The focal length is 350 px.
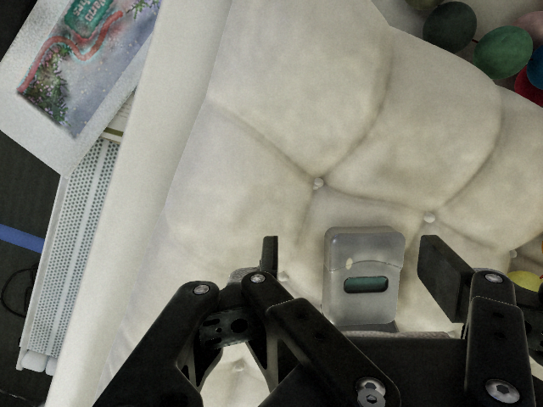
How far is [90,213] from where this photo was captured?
0.449 meters

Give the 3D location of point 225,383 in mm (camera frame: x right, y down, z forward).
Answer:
(-29, 113, 219)

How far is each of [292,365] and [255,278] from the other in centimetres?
3.1

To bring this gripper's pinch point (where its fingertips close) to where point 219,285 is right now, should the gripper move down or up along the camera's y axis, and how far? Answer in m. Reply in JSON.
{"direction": "down", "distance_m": 0.022}

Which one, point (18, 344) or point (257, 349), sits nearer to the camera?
point (257, 349)

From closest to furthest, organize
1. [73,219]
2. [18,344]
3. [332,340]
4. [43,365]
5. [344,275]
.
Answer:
[332,340] → [344,275] → [73,219] → [43,365] → [18,344]

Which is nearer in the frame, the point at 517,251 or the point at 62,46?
the point at 517,251

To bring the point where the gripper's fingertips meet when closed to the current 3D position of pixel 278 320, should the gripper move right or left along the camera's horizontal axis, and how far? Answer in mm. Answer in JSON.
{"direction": "left", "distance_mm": 35}

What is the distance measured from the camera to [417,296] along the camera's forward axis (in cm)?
20.1

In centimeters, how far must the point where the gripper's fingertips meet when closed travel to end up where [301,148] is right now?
5.4

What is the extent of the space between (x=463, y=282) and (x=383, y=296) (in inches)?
2.39

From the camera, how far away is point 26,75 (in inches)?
14.38

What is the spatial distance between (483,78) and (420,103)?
4.5cm

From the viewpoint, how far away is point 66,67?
14.24 inches

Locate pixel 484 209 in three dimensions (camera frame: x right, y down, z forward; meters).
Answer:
(0.113, 0.003, 0.186)

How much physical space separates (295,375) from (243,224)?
97 millimetres

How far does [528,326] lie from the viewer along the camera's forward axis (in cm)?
11.3

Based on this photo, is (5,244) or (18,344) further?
(18,344)

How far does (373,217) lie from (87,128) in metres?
0.327

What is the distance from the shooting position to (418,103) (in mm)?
166

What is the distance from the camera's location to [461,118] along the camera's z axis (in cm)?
16.8

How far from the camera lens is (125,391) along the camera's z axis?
76mm

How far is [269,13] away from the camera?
0.152 meters

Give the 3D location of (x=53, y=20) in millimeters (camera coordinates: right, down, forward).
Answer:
(-219, -183, 351)

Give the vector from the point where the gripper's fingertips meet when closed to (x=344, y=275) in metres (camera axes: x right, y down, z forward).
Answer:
(0.000, 0.014, 0.008)

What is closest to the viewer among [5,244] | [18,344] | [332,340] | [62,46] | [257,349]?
[332,340]

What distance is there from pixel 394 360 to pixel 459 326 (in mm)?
161
